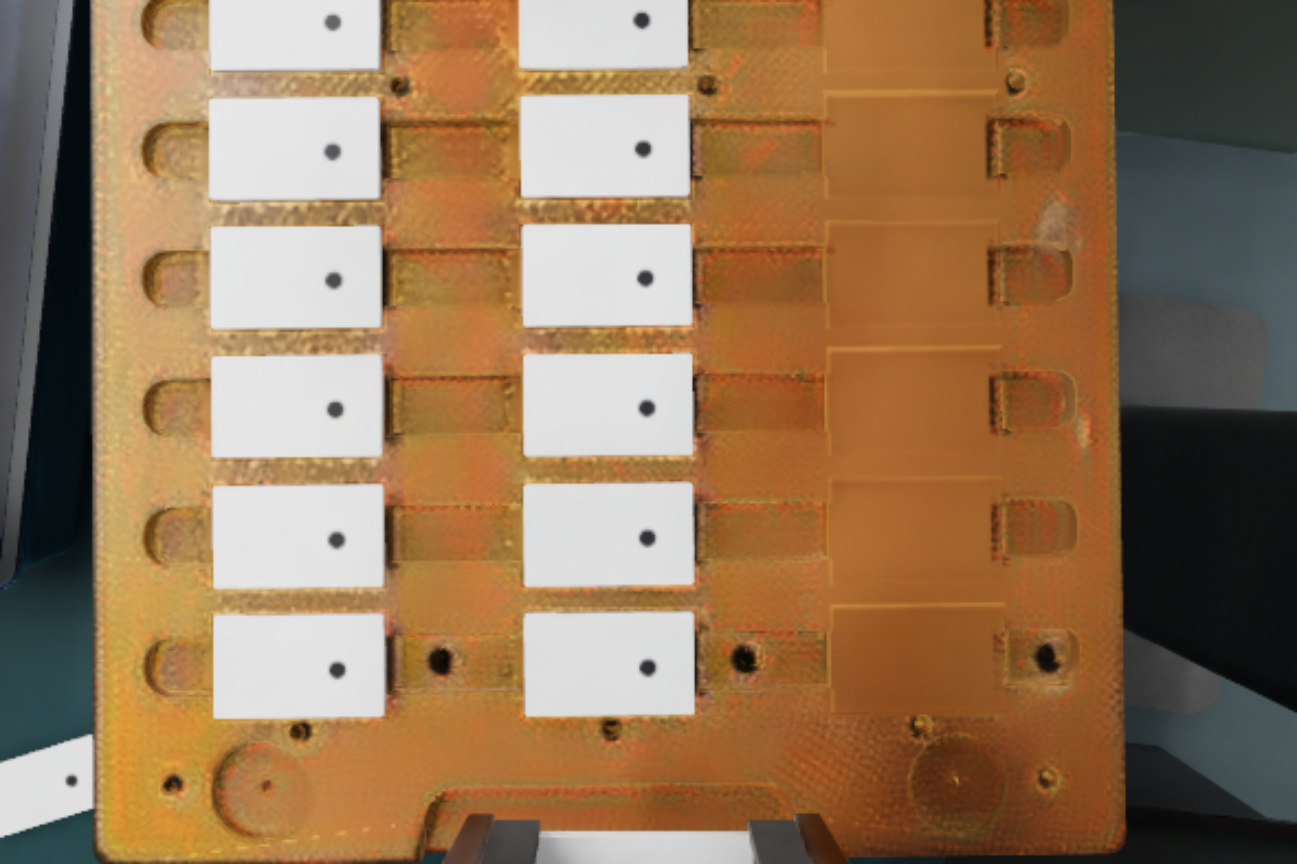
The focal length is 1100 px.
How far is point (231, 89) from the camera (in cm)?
22.9
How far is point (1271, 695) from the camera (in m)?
0.587
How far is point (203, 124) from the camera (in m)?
0.231
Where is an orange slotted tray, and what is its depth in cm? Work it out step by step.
Position in the image: (972, 539)
Opposite edges: (92, 198), (1116, 195)
Size in pixels = √((1116 - 92)² + (198 - 195)²) = 1024 px
Physical size ≈ 21.4 cm
Depth = focal length × physical size / size in pixels = 1100 × 21.4 / 1024 = 23.0 cm
